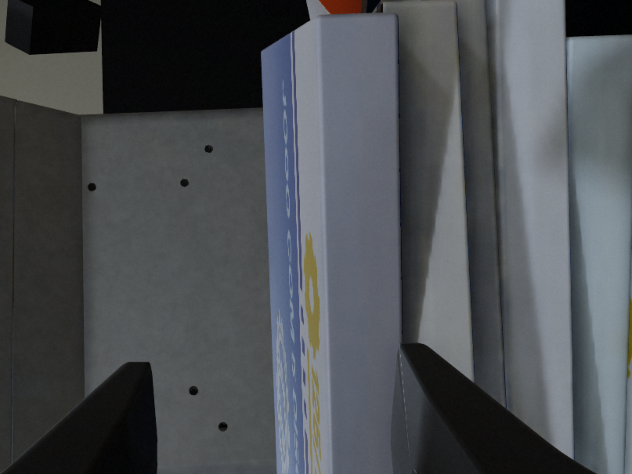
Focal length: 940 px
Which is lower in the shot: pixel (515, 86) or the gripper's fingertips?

the gripper's fingertips

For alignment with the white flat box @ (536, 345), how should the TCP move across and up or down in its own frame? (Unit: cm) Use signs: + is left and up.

[-4.7, -3.0]

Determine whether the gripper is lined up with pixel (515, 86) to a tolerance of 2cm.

no

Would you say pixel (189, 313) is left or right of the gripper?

left

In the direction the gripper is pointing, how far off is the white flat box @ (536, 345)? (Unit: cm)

5.1

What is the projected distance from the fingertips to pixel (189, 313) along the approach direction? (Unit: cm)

28.1

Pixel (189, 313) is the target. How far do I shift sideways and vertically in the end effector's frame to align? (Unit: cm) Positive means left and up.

[3.8, -18.2]

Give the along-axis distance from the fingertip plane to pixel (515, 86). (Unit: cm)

7.1

